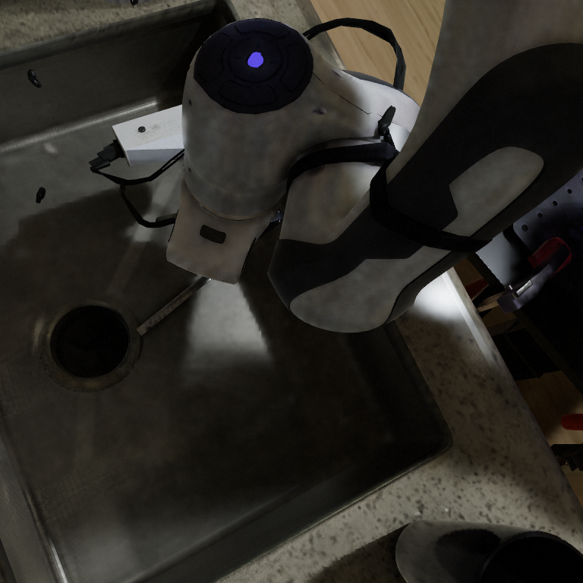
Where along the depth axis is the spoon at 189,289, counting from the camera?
628 mm.
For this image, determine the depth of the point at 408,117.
359 mm.
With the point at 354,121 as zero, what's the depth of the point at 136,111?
344 mm.
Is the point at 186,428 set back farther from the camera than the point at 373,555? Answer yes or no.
Yes.
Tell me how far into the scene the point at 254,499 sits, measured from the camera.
599 mm.
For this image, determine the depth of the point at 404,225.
253 mm.
